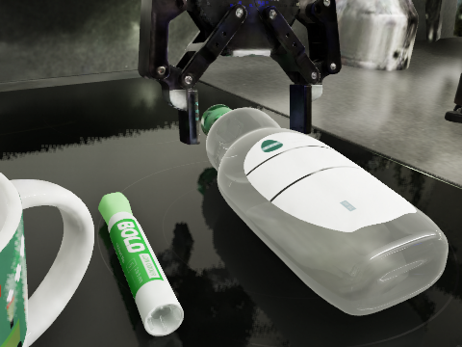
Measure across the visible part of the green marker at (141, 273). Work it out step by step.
Physical size ~ 1.8 cm
Edge pixels: (127, 281), (159, 265)
Apparent size = sqrt((159 - 127)**2 + (281 - 265)**2) = 36 px
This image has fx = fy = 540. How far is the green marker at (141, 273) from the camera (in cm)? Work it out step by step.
Distance = focal length * physical size / apparent size = 540 * 1.8 / 36 = 27.0 cm
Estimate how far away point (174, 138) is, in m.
0.487
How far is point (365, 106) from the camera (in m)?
0.654
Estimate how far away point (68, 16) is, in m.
0.621
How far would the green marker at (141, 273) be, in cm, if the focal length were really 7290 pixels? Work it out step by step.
Distance = focal length * physical size / apparent size = 7290 * 1.8 / 36 = 364.5 cm
